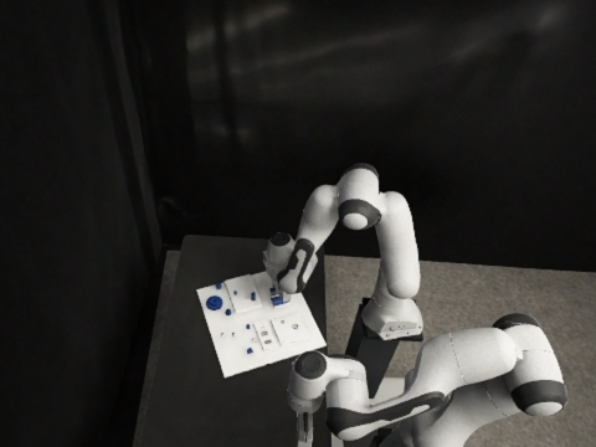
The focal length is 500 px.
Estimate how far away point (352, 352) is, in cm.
206.0
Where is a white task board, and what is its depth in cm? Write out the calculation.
Pixel: (268, 343)
Endpoints: (210, 333), (306, 303)
Size in pixels = √((306 − 210)² + (333 − 303)²) = 101 px
Actual size ≈ 38.2 cm
Depth = focal length × actual size / size in pixels = 500 × 38.2 / 101 = 189.1 cm
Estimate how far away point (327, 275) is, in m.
2.987
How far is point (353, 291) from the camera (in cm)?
291.2
